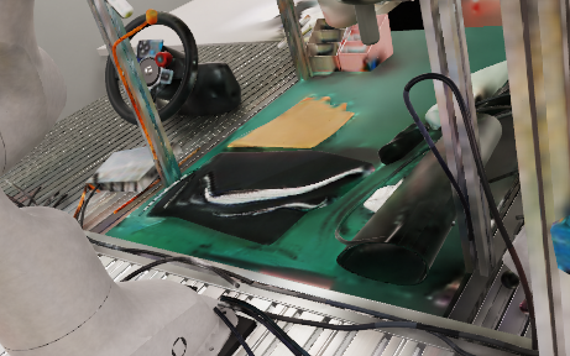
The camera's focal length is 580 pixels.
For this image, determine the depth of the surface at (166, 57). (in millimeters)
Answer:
1311
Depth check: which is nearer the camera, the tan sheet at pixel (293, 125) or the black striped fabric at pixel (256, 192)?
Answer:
black striped fabric
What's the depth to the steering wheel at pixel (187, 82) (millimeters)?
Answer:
1291
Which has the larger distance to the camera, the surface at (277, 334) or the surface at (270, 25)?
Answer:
surface at (270, 25)
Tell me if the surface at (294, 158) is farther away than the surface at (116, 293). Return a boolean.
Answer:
True
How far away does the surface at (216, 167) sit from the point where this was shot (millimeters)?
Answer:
1156
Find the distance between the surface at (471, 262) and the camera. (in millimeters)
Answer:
696
